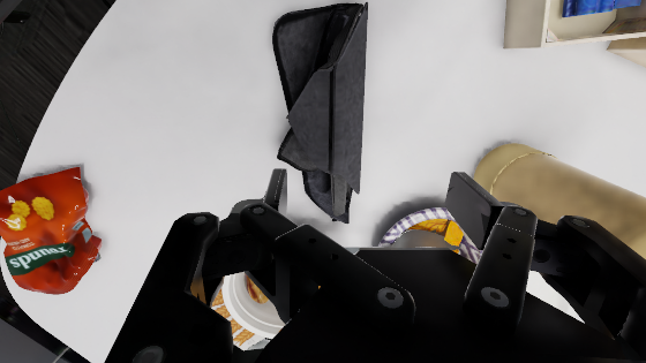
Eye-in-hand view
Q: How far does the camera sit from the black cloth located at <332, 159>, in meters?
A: around 0.324 m
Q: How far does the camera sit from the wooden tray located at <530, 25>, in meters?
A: around 0.311 m
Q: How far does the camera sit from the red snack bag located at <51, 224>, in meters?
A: around 0.356 m
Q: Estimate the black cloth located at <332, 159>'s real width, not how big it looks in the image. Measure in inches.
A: around 3.6 in
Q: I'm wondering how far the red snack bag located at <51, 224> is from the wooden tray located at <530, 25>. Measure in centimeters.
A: around 56.7 cm
